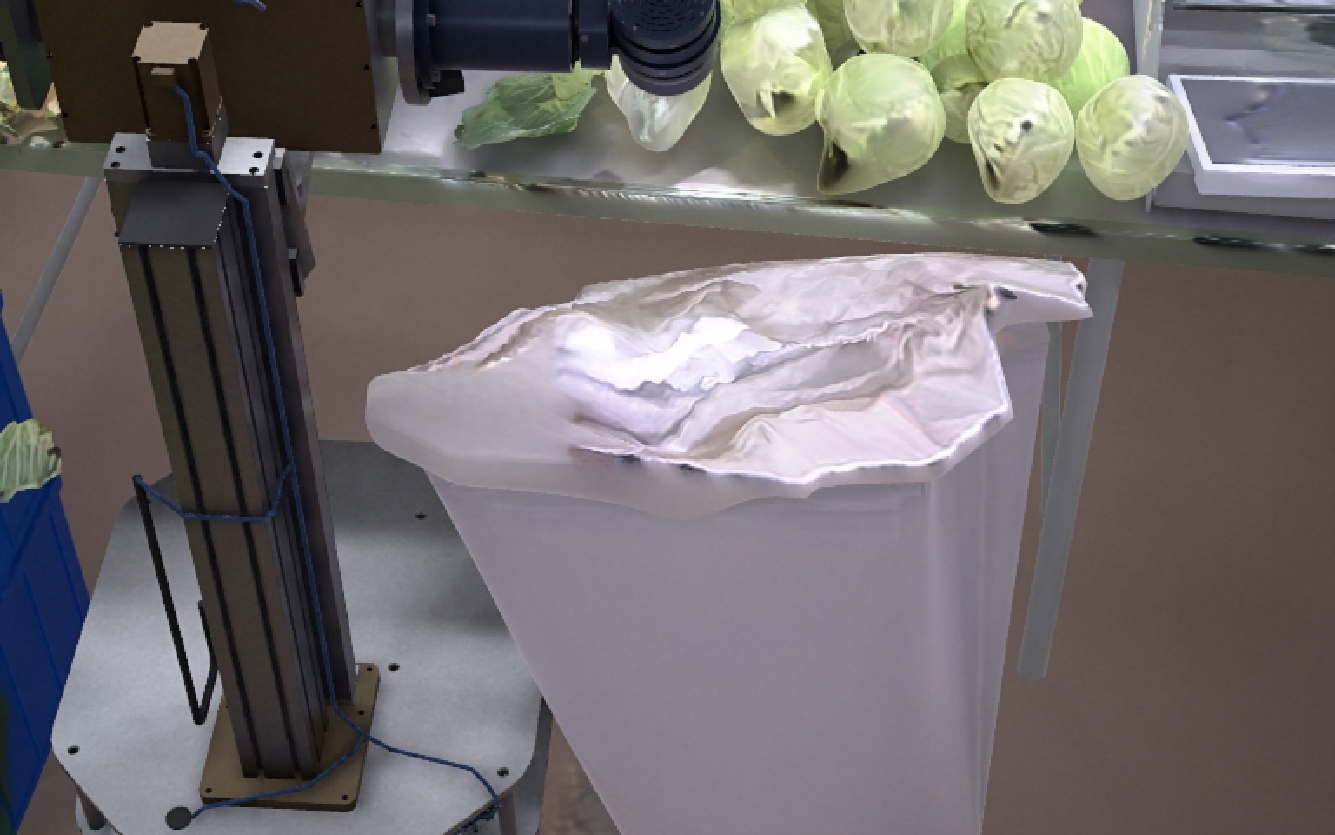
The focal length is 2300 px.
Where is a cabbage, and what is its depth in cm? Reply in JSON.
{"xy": [774, 91], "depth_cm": 243.9}
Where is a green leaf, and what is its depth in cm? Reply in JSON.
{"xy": [534, 94], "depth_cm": 256.3}
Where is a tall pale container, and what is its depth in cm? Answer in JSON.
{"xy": [803, 651], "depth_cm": 233.9}
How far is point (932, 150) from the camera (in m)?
2.44
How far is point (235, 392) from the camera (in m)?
2.04
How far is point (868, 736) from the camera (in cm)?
243.5
